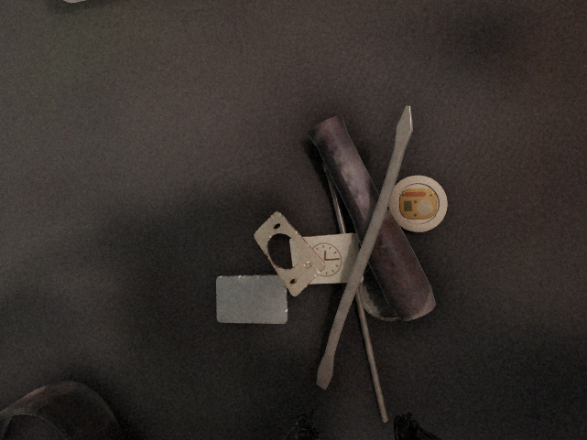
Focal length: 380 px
Query: How far does pixel (x=490, y=337) sit from the blue-grey rectangular plate at (x=238, y=294) (cm)?
Result: Around 10.0 cm.
Query: is the screwdriver handle at (x=392, y=275) behind the blue-grey rectangular plate at (x=238, y=294) depth-wise
Result: no
Query: How far do you reckon the screwdriver handle at (x=392, y=275) is from pixel (x=135, y=378) (cm)?
Result: Straight line: 12.2 cm.
Query: Is pixel (x=433, y=254) nearer than 7 cm to the camera or not?
Result: no
Query: Verify: pixel (x=216, y=183) has smaller depth from the camera than pixel (x=28, y=435).
Result: yes
